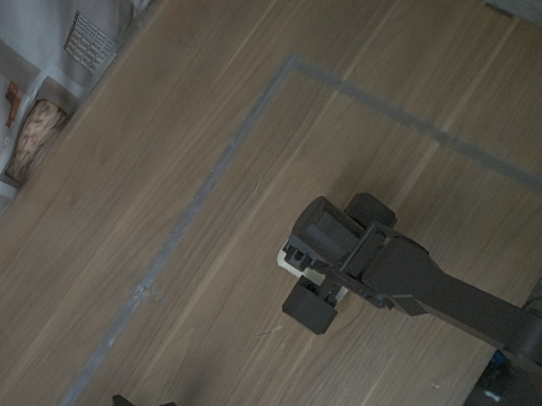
Query: What's the depth of the surface at (484, 174) in this frame, in m?
Result: about 1.30 m
Query: At what distance from the camera does the surface at (290, 305) appear, in m?
Result: about 1.12 m
Query: From where this photo was taken, how far away is the surface at (37, 36), in m?
Result: about 1.30 m
Query: Depth-wise, which is further back, the surface at (538, 353) or the surface at (413, 396)?
Result: the surface at (413, 396)
Query: Kindly provide the distance between the surface at (484, 174) and the surface at (290, 305). In m, please.
Result: about 0.37 m
